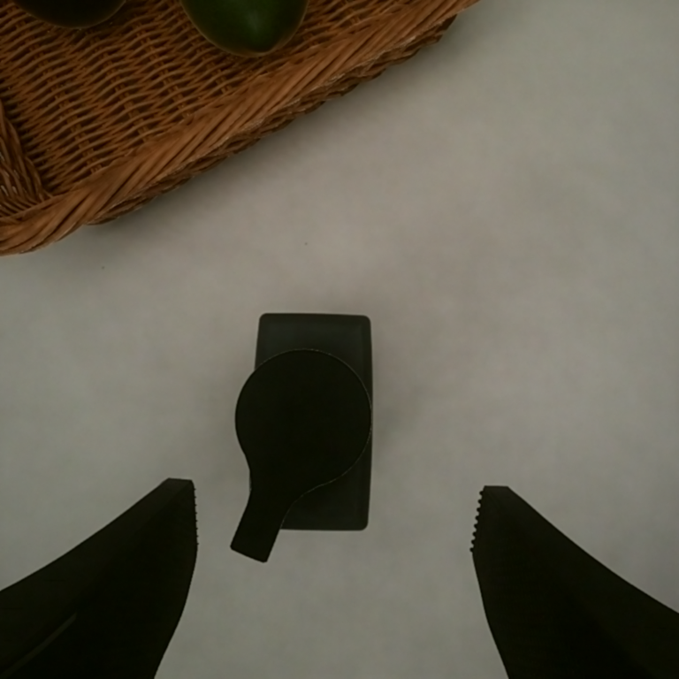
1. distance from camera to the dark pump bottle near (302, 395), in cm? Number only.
11.5
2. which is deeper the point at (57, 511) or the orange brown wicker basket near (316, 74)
point at (57, 511)
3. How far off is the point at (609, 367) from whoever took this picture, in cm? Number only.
25.4
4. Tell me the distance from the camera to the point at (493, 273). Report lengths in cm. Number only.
26.2
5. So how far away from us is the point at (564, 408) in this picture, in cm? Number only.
25.1
